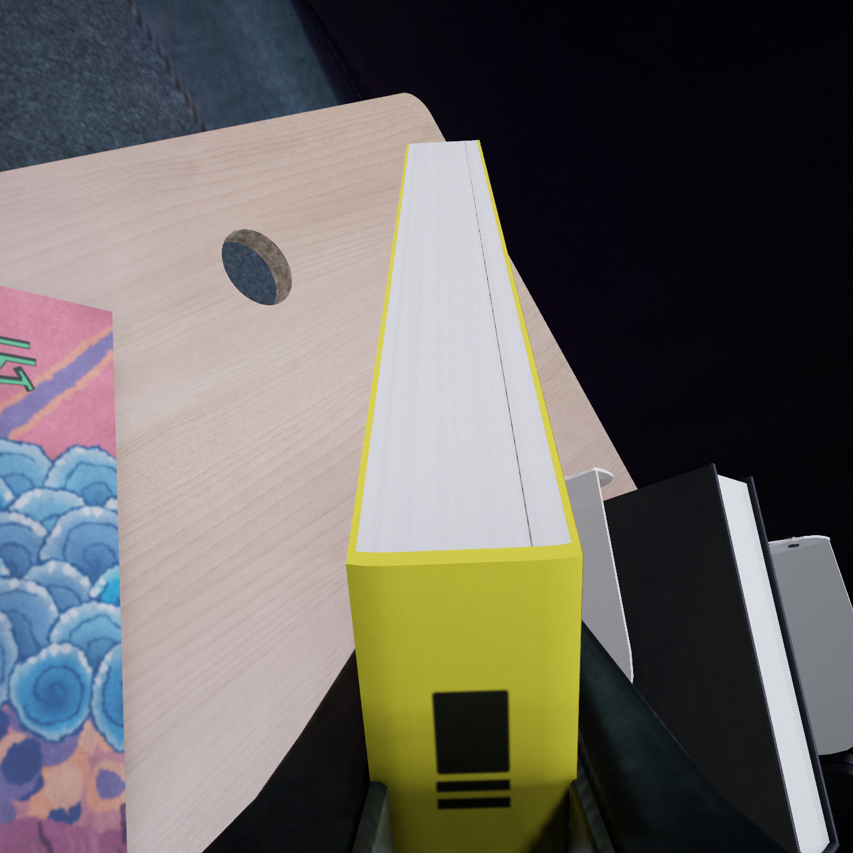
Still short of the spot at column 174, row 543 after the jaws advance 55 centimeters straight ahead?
no
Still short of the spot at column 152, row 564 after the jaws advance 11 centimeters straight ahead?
yes
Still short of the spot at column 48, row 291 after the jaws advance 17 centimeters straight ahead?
yes
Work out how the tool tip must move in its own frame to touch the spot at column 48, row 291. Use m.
0.184 meters to the left; 0.095 meters down; 0.337 meters forward
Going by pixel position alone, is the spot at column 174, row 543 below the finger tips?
no
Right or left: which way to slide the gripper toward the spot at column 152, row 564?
left
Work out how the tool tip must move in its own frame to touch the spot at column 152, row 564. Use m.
0.132 meters to the left; 0.200 meters down; 0.263 meters forward
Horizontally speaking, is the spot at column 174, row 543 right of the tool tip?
no
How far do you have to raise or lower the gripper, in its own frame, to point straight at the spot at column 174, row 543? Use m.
0.199 meters down
